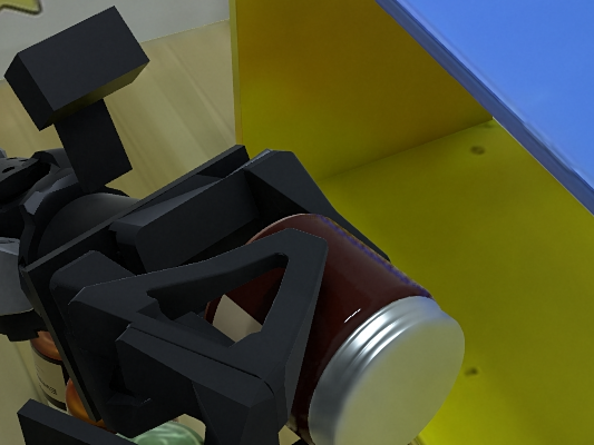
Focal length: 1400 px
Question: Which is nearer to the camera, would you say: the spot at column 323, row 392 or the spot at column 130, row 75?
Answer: spot at column 323, row 392

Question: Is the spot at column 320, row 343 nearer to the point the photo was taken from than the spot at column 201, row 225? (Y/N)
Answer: Y

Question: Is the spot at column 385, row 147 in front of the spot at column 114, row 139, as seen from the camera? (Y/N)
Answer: N

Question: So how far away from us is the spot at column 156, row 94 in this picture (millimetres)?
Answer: 1123

